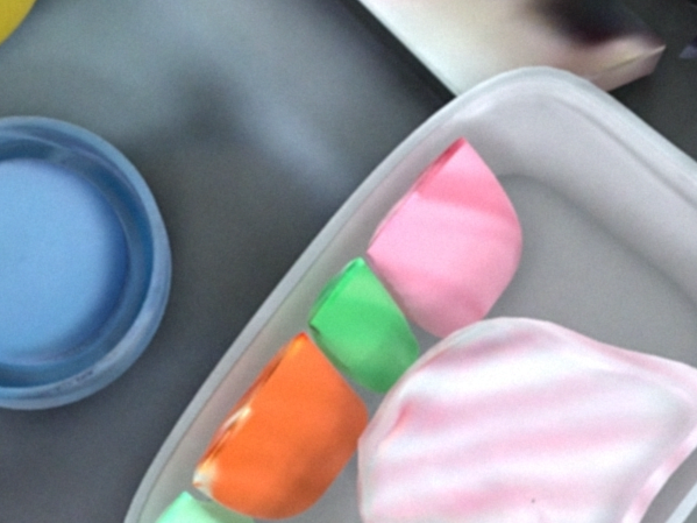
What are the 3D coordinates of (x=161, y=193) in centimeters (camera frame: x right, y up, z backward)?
(-6.2, 2.2, -75.7)

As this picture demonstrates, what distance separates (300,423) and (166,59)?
0.160 metres

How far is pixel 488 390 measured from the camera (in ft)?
2.153

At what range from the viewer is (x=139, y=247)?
2.443 ft

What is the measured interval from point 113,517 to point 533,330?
16.3 centimetres

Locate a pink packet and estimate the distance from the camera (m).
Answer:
(426, 235), 0.676 m

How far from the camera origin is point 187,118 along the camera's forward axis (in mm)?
762

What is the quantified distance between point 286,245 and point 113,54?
3.46 inches

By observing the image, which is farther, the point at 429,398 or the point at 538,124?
the point at 538,124

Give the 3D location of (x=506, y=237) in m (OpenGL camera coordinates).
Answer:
(0.050, 0.008, -0.714)

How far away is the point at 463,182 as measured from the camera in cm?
68.7

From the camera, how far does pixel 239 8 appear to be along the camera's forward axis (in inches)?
30.27

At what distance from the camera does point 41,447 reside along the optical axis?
74.1cm

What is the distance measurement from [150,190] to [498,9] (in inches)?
5.12

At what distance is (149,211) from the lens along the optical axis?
724 mm

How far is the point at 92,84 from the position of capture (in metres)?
0.764

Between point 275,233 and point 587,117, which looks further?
point 275,233

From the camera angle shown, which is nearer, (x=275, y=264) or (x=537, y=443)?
(x=537, y=443)
